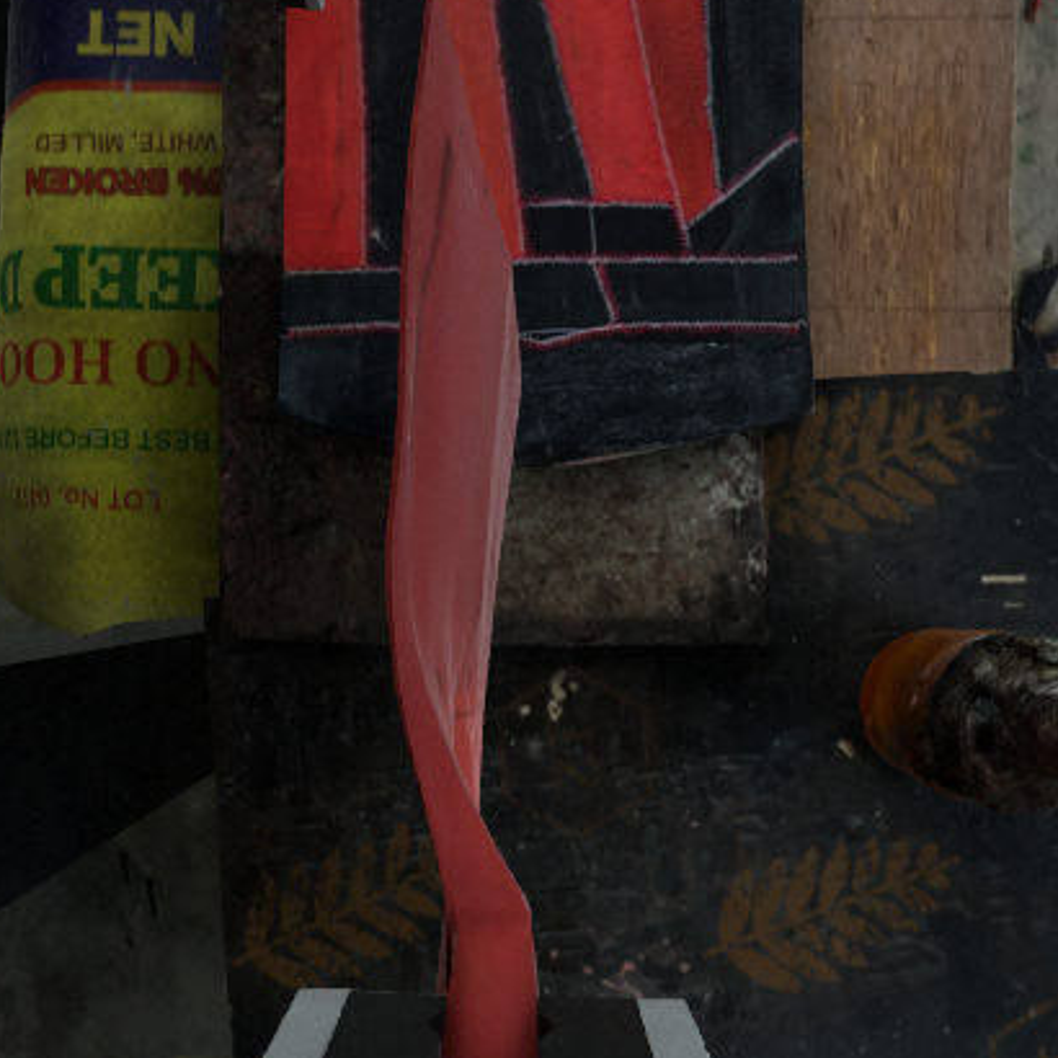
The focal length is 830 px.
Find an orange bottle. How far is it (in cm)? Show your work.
Pixel: (961, 723)
Edge pixels: (998, 812), (1005, 632)
Apparent size = √((1005 − 998)² + (812 − 632)²) = 180 px
Actual size ≈ 6.1 cm
Distance from the camera = focal length × actual size / apparent size = 830 × 6.1 / 180 = 28.1 cm
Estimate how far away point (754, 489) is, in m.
0.336
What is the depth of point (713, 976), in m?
0.355
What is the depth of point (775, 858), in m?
0.353
